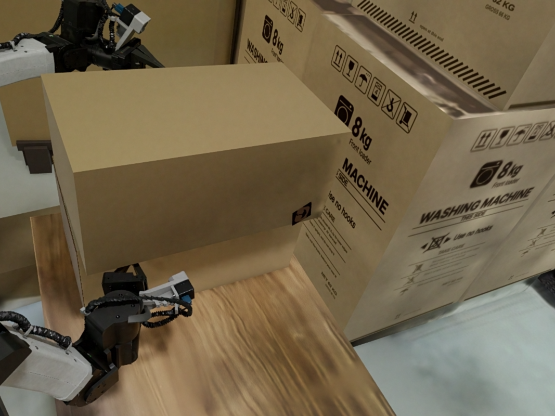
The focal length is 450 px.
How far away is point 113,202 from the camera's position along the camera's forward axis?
675mm

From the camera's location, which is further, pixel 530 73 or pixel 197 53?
pixel 197 53

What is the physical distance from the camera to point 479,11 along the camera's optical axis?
3.717ft

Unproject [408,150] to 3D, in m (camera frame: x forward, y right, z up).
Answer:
(1.179, 0.344, 0.151)

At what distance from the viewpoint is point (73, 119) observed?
2.271 ft

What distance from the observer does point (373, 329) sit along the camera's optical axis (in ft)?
5.73

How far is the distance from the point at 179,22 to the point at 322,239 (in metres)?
1.20

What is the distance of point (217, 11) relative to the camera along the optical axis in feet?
6.74

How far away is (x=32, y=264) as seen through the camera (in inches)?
63.94

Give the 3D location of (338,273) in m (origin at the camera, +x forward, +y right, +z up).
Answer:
(1.576, 0.214, -0.229)

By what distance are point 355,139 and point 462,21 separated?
420 millimetres

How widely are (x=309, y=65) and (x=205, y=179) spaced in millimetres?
917

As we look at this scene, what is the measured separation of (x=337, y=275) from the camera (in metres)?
1.58

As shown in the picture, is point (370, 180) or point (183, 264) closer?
point (183, 264)

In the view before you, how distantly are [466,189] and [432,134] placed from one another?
289 millimetres

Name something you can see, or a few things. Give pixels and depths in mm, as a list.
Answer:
- dark pallet (40, 164): 2242 mm
- carton (156, 175): 681 mm

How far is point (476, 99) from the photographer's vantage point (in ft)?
3.78

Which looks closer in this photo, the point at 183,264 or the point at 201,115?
the point at 201,115
